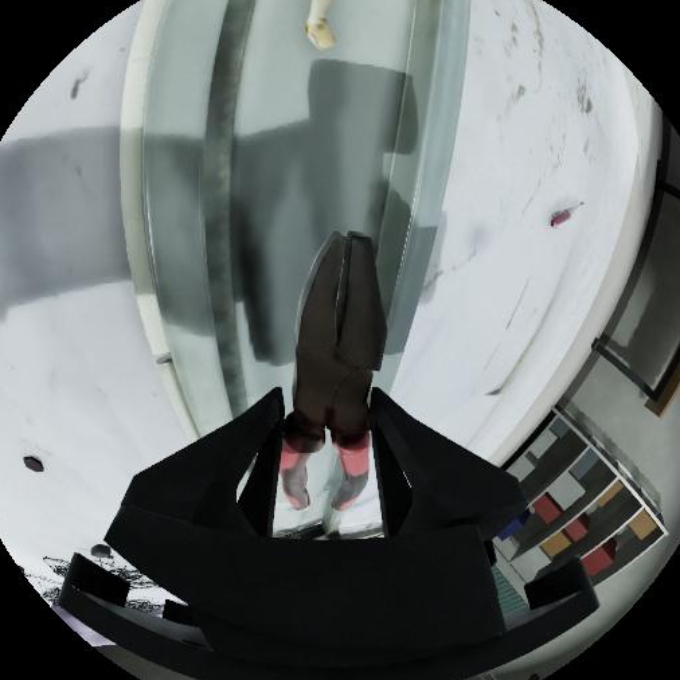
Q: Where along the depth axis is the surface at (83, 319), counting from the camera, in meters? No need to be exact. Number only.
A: 0.08
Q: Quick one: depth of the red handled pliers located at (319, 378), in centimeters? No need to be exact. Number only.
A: 9
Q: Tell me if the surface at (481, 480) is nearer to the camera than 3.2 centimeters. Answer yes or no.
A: No
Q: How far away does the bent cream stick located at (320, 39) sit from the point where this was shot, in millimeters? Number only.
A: 58
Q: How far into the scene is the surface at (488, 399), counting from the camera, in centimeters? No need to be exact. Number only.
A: 41
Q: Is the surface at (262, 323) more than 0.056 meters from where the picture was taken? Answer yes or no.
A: Yes
